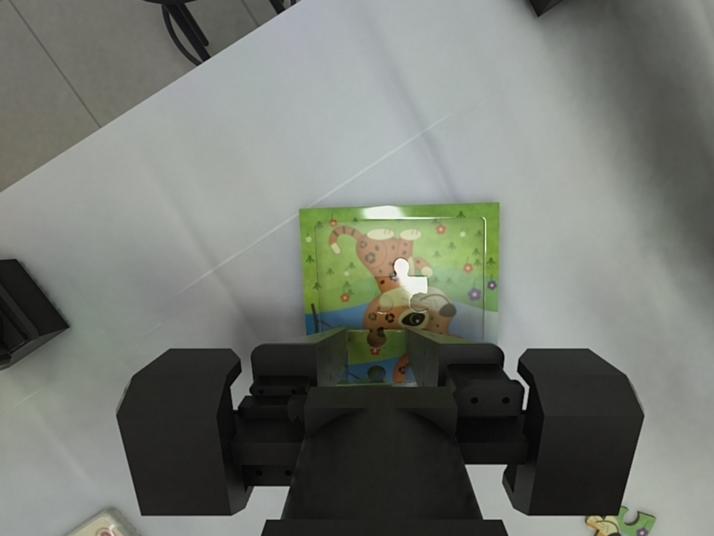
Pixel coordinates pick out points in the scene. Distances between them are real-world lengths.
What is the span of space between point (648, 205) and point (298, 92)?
26.7cm

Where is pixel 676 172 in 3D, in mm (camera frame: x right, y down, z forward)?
(235, -71, 187)

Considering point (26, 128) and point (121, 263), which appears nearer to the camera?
point (121, 263)

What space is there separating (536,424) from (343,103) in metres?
0.211

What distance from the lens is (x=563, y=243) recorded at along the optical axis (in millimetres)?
198

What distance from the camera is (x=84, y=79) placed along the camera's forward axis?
0.929 meters

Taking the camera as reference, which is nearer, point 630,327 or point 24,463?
point 630,327

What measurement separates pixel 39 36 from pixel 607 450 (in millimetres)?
1560

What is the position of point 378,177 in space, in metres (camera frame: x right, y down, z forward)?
(0.017, -0.067, 0.200)

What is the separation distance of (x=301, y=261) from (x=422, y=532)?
0.174 meters

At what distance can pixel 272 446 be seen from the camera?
0.106 m

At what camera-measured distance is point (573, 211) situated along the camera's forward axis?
19.4 cm

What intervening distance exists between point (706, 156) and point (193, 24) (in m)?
1.111

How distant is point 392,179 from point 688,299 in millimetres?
245

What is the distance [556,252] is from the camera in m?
0.199

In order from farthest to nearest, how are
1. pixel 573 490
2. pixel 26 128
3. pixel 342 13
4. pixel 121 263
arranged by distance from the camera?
1. pixel 26 128
2. pixel 121 263
3. pixel 342 13
4. pixel 573 490

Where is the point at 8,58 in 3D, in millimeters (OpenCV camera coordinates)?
(-1078, -660, 935)

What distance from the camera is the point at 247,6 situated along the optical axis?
873mm

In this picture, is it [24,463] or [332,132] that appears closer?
[332,132]

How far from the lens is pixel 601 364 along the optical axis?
0.100 m

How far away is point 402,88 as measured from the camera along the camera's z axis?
19.1cm

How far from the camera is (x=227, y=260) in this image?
214 millimetres

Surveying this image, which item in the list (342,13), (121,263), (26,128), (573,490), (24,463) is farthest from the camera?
(26,128)
